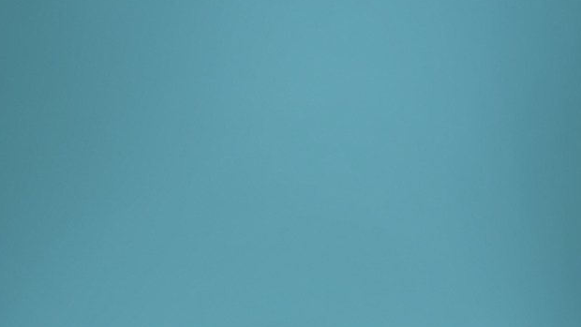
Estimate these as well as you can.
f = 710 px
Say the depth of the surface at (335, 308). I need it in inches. The surface at (335, 308) sits about 4.8 inches away.
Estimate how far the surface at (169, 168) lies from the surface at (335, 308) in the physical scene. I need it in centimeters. Around 4.2 centimeters.
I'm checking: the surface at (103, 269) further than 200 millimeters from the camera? No.
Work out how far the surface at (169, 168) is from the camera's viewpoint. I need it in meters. I'd say 0.098 meters.
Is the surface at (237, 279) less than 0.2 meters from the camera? Yes.
